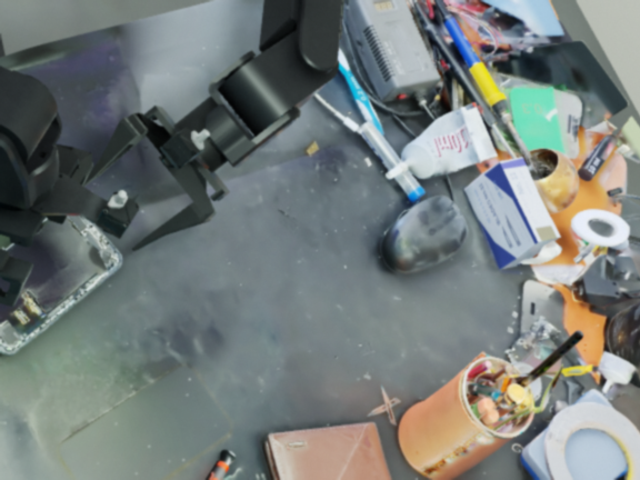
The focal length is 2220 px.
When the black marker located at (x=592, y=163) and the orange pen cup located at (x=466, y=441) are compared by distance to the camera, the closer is the orange pen cup.
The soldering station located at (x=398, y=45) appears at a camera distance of 7.6 ft.
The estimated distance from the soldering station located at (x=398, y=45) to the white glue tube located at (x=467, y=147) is 0.4 ft.
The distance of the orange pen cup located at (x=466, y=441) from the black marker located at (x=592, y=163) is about 1.5 ft.
